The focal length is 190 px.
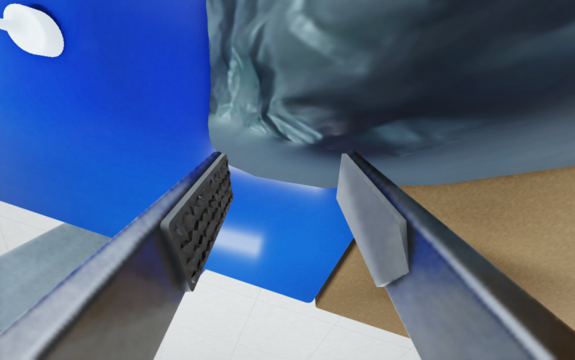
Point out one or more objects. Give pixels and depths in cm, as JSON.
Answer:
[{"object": "nozzle cap", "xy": [24, 27], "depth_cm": 14.9}]

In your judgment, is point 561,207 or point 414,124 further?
point 561,207

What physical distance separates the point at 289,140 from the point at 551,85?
0.160 metres

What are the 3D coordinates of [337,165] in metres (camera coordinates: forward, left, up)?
(0.169, -0.044, 0.013)

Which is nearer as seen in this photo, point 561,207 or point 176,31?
point 176,31

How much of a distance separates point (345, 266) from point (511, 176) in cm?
18.3

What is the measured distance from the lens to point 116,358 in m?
0.032

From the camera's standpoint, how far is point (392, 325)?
26.9cm

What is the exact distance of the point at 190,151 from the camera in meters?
0.195

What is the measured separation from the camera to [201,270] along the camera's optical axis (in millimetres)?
58

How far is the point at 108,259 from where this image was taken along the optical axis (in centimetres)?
3.4

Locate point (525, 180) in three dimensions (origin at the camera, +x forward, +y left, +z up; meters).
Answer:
(0.176, -0.218, 0.000)

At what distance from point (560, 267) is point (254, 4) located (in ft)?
1.277

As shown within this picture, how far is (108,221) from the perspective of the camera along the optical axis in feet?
0.791

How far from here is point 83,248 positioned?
36.3 centimetres

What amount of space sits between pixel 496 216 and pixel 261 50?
26.5 centimetres

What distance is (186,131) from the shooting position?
187 millimetres

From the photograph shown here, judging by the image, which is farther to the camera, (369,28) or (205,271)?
(205,271)
